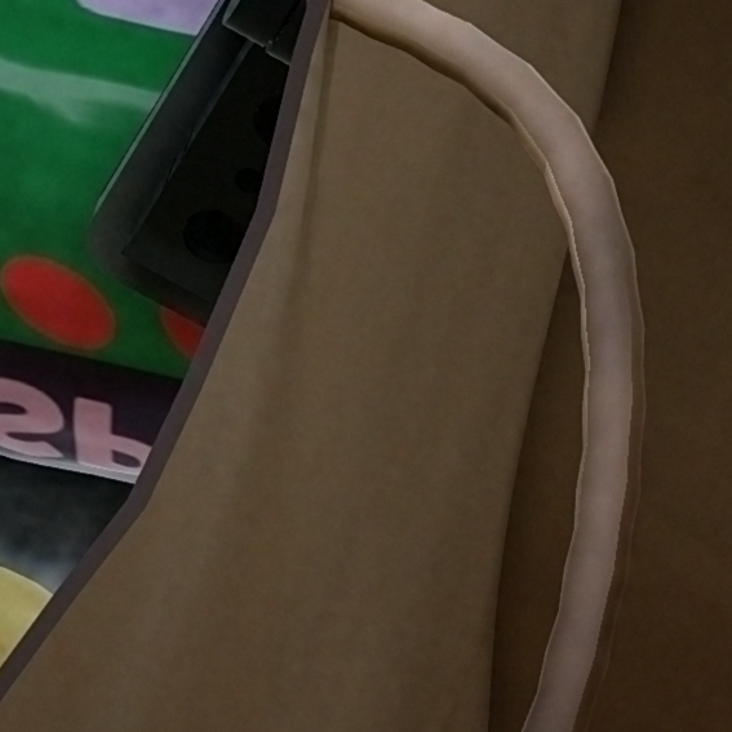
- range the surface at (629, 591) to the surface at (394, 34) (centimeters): 19.3
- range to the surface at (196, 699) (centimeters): 29.5
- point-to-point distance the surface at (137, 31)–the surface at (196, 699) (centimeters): 25.6
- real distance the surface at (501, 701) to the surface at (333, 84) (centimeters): 20.4
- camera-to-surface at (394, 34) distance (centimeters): 25.9
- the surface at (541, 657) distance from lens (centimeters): 46.0
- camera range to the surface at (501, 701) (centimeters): 46.8
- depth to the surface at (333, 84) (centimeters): 27.0
